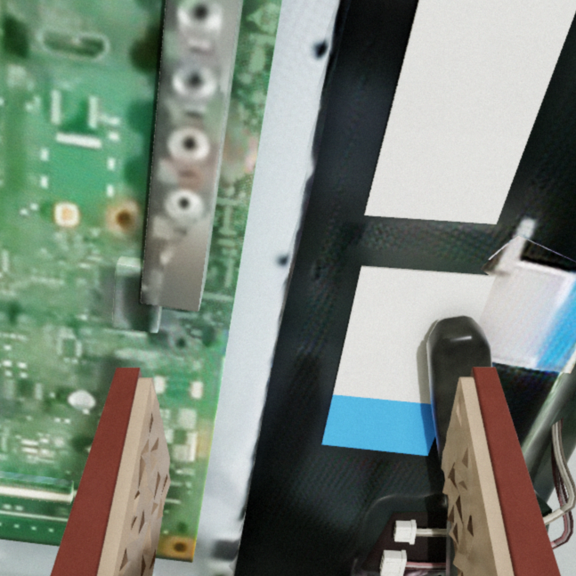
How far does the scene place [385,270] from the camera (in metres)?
0.198

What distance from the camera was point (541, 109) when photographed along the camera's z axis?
0.176m

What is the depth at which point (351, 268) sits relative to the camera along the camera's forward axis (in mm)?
199

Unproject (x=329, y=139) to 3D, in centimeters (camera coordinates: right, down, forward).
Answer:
(1.0, -3.5, 18.1)

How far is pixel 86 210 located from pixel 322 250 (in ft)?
0.193

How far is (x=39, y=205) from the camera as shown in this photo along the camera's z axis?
17.6 centimetres

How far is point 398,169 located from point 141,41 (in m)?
0.066

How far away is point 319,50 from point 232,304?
0.064 m

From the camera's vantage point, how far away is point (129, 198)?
0.174m

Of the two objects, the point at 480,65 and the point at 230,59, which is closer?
the point at 230,59

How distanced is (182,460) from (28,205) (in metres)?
0.083

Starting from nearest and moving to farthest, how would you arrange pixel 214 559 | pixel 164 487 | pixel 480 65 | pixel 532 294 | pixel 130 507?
pixel 130 507, pixel 164 487, pixel 480 65, pixel 532 294, pixel 214 559

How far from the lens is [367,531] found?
10.09 inches

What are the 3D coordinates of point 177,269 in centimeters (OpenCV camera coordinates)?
(-2.4, -0.4, 16.9)

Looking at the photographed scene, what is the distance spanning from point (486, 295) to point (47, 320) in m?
0.112

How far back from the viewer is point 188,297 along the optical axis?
172mm

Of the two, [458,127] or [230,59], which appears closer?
[230,59]

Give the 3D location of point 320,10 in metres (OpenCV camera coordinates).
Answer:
(0.007, -0.056, 0.154)

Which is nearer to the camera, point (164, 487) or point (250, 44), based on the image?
point (164, 487)

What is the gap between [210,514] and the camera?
0.752 feet

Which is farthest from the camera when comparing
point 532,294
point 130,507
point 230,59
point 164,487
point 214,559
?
point 214,559

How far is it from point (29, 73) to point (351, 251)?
0.086m

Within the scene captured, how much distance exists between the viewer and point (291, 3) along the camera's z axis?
15.3 centimetres
